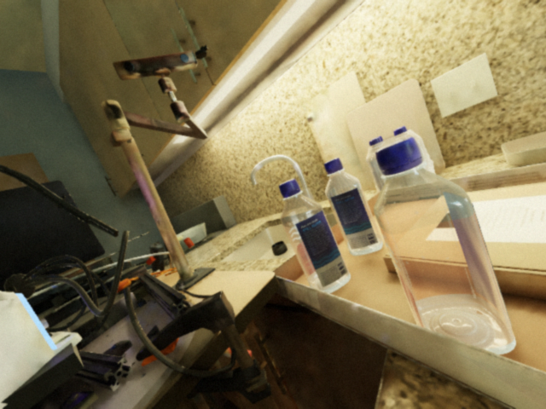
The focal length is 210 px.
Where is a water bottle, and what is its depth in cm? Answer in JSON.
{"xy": [351, 226], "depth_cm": 36.2}
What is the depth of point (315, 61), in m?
0.78
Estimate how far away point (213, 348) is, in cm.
24.1
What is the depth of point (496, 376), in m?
0.13
